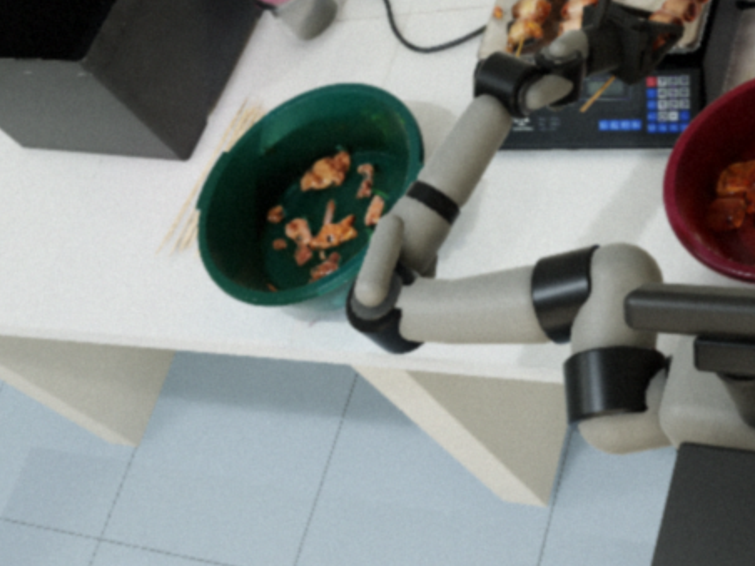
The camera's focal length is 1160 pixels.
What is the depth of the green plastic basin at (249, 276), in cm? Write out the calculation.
True size ≈ 36.2 cm
Edge pixels: (241, 302), (365, 83)
Size in the image = sqrt((365 - 241)^2 + (302 - 83)^2) = 252 px
Depth = focal length * true size / size in the image = 1160 * 36.2 / 252 = 166.6 cm
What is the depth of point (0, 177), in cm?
215.5
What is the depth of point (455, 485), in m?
2.455
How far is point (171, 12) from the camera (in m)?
1.849
